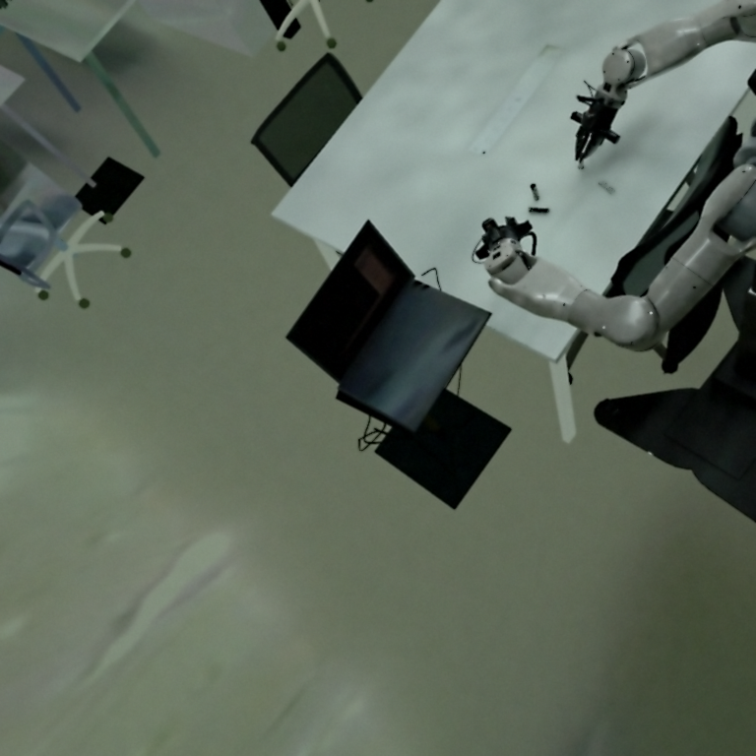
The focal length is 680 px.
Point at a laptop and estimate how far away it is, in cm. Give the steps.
Pixel: (347, 323)
Endpoints: (321, 287), (451, 378)
Size in the image = √((451 - 321)² + (378 - 287)²) = 159 px
Actual size ≈ 39.0 cm
Depth = focal length × actual size / size in the image = 680 × 39.0 / 159 = 166.8 cm
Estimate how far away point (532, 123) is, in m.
2.089
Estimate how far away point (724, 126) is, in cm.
169.3
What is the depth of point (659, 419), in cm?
226.2
